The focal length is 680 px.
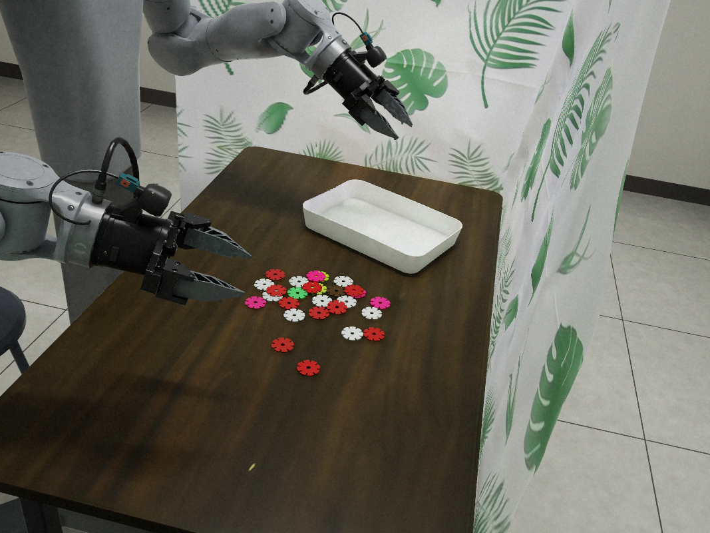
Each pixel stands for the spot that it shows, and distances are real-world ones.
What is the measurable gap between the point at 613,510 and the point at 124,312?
1.336 meters

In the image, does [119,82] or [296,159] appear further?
[296,159]

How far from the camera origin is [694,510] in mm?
1744

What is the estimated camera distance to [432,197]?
1445 millimetres

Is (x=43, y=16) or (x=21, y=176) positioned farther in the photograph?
(x=43, y=16)

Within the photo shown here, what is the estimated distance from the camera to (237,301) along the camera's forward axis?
106.9 cm

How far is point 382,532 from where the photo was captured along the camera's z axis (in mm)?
741

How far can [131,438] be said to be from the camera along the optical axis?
819mm

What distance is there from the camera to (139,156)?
1.145m

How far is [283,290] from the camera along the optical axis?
1.098 m

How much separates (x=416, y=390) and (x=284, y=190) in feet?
2.019

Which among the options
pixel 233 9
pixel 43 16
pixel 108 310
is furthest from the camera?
pixel 233 9

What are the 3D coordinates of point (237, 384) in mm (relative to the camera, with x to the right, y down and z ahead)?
(-156, 157, 913)

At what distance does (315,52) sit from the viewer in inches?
44.62

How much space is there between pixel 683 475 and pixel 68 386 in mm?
1638

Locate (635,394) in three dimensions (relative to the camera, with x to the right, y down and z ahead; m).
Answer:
(0.873, 0.396, 2.106)

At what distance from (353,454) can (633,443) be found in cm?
138.1
